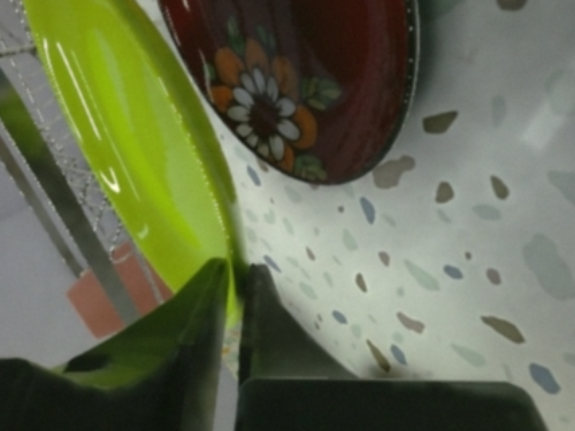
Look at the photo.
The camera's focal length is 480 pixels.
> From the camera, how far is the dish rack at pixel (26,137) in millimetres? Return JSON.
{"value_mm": 241}
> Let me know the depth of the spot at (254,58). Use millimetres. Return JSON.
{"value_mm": 228}
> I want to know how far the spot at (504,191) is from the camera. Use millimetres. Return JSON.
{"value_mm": 169}
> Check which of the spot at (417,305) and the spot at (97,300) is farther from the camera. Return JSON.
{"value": "spot at (97,300)"}
